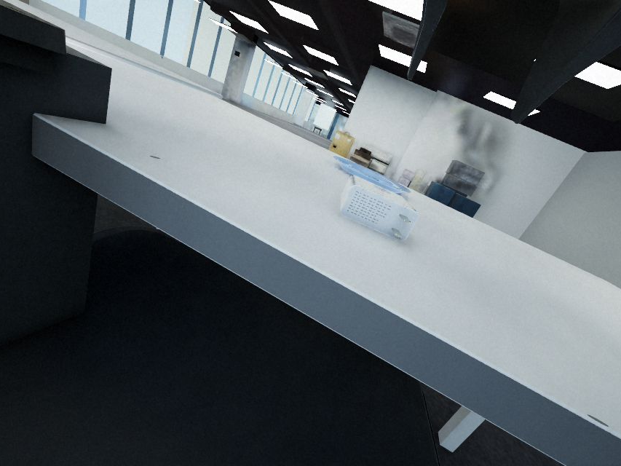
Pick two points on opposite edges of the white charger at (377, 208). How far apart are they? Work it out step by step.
True size ≈ 6.7 cm
Edges: (342, 192), (414, 225)
Size in the image = sqrt((414 - 342)^2 + (225 - 192)^2) = 79 px
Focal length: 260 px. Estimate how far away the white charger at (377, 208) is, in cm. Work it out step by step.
Depth = focal length * true size / size in the image = 260 * 6.7 / 79 = 22.1 cm
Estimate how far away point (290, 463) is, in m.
0.196
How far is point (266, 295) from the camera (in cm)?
35.5
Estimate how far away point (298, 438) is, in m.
0.213
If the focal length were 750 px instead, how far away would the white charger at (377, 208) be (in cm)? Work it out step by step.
Depth = focal length * true size / size in the image = 750 * 6.7 / 79 = 63.6 cm
